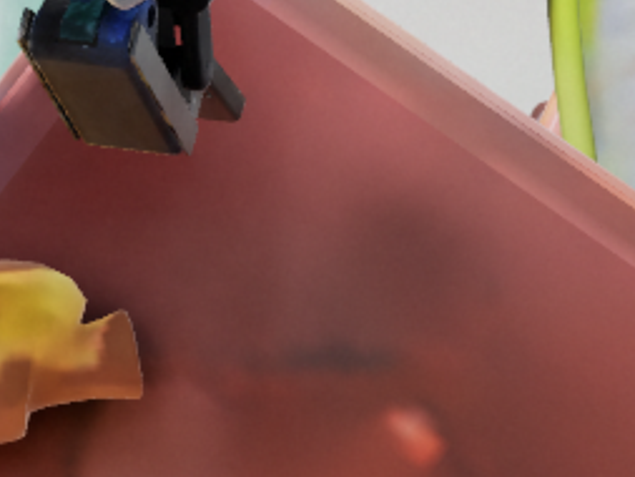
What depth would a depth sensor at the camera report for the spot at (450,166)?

Around 1.63 m.

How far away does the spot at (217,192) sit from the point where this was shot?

Around 1.62 m.

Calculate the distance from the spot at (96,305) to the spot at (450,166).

Around 0.11 m.

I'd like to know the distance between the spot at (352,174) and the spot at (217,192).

Around 0.04 m.

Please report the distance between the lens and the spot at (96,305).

Around 1.61 m.

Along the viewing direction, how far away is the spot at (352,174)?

Around 1.62 m.

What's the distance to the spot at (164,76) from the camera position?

Around 1.43 m.

